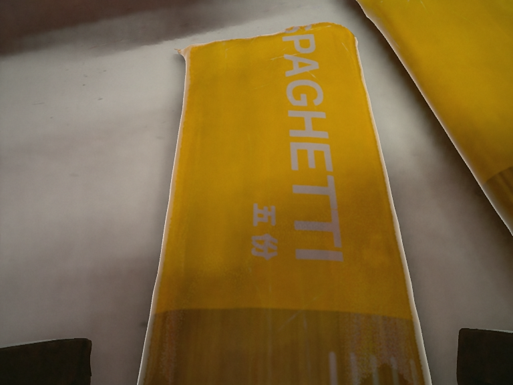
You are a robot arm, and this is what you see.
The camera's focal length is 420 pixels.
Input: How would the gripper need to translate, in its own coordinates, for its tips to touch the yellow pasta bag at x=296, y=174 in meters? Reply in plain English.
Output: For the jaws to reach the yellow pasta bag at x=296, y=174, they need to travel 0.011 meters to the right, 0.044 meters up and 0.046 meters forward.
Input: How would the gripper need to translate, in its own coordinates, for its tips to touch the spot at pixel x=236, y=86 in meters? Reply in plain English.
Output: For the jaws to reach the spot at pixel x=236, y=86, they need to travel 0.011 meters to the left, 0.078 meters up and 0.079 meters forward.
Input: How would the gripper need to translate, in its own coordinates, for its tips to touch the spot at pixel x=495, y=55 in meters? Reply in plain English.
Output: For the jaws to reach the spot at pixel x=495, y=55, they need to travel 0.098 meters to the right, 0.091 meters up and 0.085 meters forward.
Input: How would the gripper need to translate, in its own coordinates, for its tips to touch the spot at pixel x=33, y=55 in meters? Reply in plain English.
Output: For the jaws to reach the spot at pixel x=33, y=55, they need to travel 0.128 meters to the left, 0.104 meters up and 0.146 meters forward.
